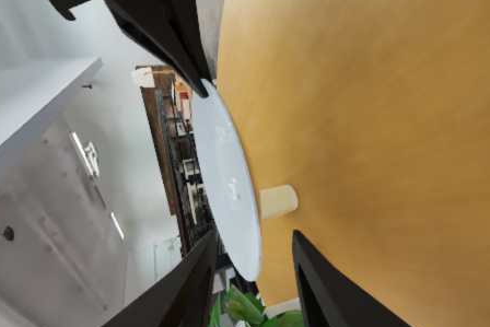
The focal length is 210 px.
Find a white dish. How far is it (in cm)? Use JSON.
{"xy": [222, 159], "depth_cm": 19.1}
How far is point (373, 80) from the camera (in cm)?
20.2
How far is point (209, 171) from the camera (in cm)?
23.2
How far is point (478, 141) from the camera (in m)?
0.141
